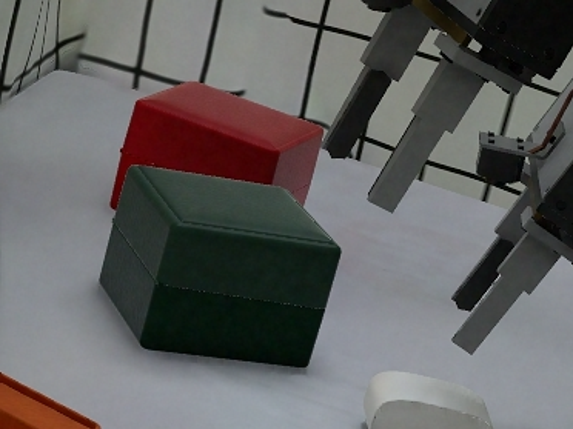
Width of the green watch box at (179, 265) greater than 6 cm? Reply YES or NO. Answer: YES.
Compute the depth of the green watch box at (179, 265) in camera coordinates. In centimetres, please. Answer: 128
